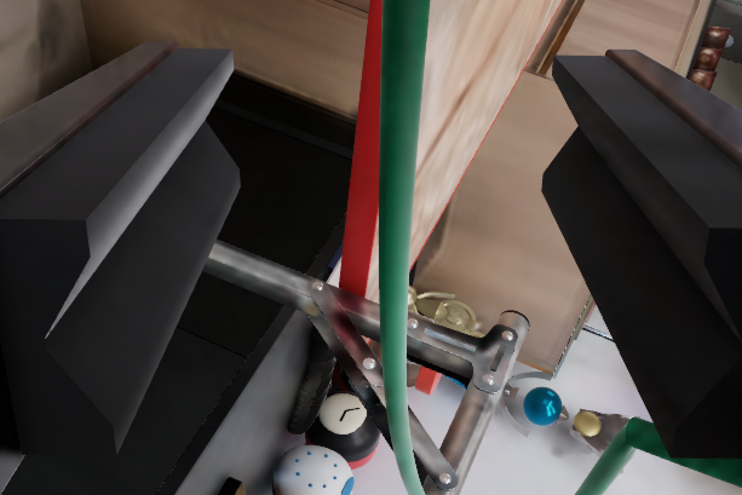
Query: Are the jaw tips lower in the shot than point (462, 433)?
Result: no
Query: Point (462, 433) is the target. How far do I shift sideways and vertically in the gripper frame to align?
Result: right by 4 cm, down by 28 cm
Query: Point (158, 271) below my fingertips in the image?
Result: yes
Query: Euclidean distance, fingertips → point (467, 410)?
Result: 45 cm
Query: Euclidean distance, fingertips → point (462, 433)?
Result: 44 cm
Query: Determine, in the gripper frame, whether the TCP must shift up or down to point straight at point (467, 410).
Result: down
